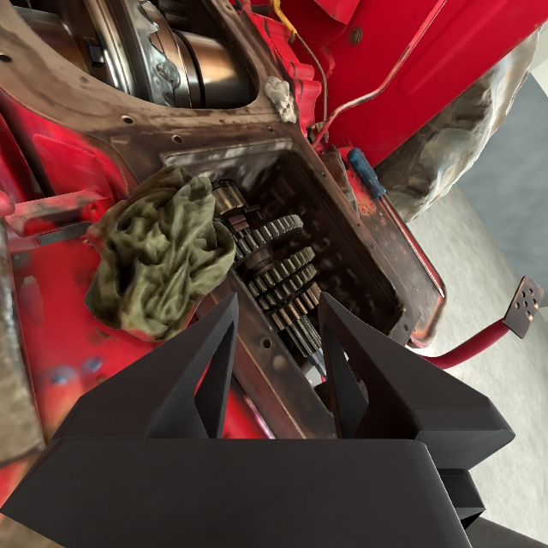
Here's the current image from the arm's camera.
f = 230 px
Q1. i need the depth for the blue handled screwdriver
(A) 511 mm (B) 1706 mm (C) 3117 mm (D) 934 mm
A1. A

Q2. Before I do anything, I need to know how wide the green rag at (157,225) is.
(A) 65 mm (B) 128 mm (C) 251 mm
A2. B

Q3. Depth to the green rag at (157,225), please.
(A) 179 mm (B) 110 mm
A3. A

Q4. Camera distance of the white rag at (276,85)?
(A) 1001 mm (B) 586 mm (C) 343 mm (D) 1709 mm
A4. C

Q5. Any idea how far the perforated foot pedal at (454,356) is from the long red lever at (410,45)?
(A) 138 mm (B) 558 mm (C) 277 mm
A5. B

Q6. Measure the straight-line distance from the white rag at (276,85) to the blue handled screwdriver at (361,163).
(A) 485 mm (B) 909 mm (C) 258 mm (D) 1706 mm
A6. C

